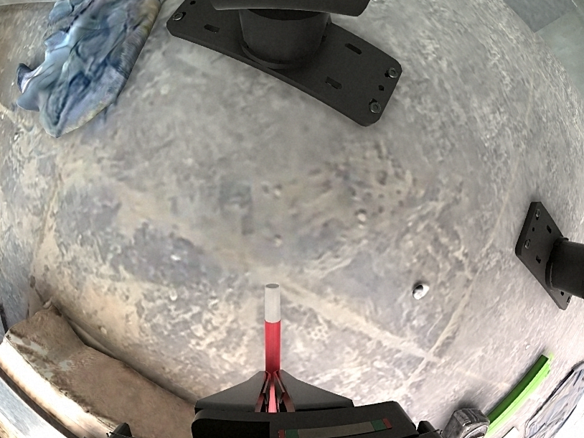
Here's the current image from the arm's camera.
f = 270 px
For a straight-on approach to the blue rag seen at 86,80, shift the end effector 0.161 metres to the left and 0.221 metres up.
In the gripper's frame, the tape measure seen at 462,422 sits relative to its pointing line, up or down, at 0.137 metres down.
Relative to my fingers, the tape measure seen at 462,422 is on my right.
